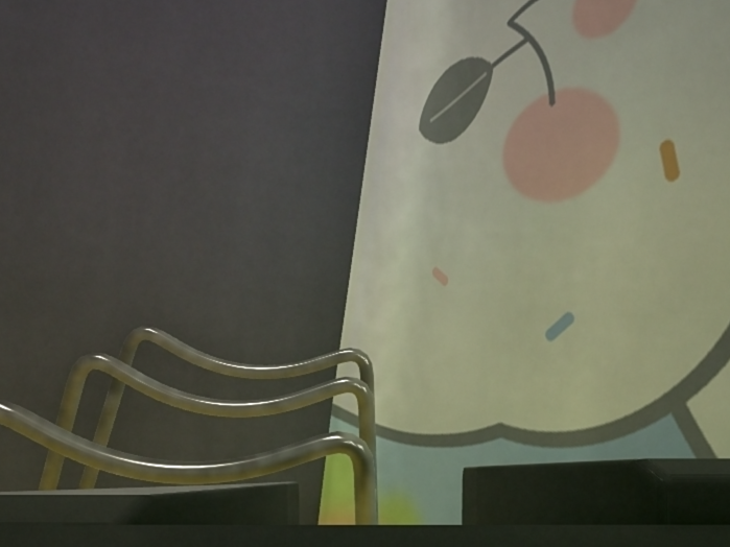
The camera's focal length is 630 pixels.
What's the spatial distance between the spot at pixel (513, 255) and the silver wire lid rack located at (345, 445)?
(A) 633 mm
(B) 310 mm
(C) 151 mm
(C)
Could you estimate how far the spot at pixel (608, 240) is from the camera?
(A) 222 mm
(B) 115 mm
(A)
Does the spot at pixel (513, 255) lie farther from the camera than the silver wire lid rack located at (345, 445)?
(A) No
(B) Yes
(B)
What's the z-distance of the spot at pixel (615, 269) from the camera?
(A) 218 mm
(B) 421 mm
(A)
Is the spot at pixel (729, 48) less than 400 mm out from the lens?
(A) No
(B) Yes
(B)
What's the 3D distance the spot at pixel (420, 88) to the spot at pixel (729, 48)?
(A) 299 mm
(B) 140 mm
(B)
